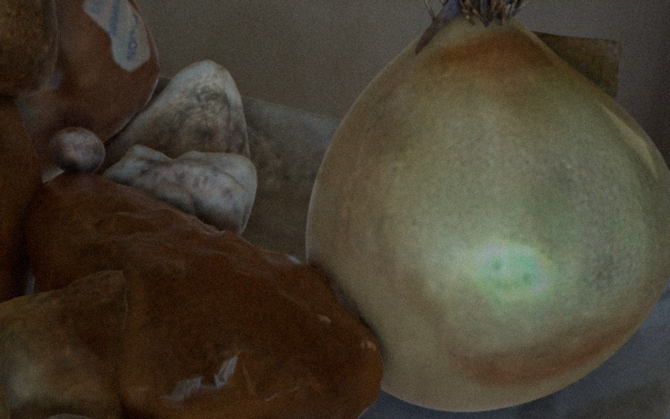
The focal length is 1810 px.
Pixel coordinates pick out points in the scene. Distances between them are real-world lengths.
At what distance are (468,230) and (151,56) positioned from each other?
0.15 meters

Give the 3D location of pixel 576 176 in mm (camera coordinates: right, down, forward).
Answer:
(54, -7, 402)

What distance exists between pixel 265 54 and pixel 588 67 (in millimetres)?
428

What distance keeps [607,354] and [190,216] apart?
10.5 centimetres

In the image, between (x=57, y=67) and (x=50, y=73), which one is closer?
(x=50, y=73)

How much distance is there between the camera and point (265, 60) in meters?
0.85

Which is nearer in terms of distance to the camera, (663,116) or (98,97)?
(98,97)

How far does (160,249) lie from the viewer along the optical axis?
0.40 meters

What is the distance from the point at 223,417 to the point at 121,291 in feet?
0.12

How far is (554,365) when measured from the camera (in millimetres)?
412

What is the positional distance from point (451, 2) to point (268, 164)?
13.1 cm

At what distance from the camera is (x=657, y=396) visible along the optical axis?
1.406ft

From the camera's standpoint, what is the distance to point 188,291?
38.9 cm

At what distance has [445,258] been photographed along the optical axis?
0.40 meters

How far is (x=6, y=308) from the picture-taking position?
1.255ft

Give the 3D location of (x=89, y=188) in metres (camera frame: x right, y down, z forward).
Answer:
(-0.059, -0.005, 0.435)

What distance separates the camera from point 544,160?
40.0 cm

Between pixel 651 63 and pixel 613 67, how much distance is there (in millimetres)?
1066

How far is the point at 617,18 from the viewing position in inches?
53.33

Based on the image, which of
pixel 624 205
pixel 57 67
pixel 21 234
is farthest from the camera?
pixel 57 67

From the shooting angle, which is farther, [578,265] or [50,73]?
[50,73]

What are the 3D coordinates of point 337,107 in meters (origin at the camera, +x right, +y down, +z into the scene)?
(0.001, -0.053, 0.936)

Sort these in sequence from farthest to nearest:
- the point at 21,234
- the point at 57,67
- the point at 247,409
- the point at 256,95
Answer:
the point at 256,95 → the point at 57,67 → the point at 21,234 → the point at 247,409
